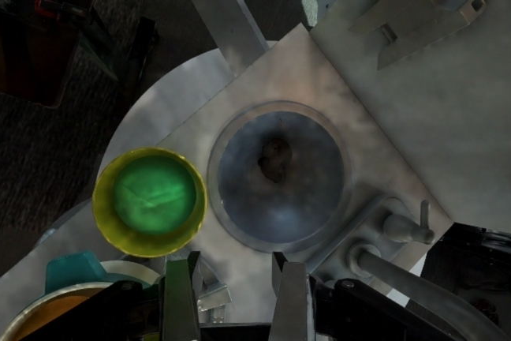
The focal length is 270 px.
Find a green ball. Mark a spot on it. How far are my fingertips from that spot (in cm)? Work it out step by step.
Where the fingertips would meet: pixel (237, 265), depth ≈ 16.8 cm
Green ball: pixel (144, 192), depth ≈ 18.3 cm
Forward = object depth − fingertip depth = 18.3 − 16.8 = 1.5 cm
Right of the fingertips ≈ -6.3 cm
Down from the fingertips ≈ -4.5 cm
Total distance = √(forward² + right² + down²) = √(1.5² + (-6.3)² + (-4.5)²) = 7.9 cm
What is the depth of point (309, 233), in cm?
29.9
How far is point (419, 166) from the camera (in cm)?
30.3
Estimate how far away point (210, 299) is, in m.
0.25
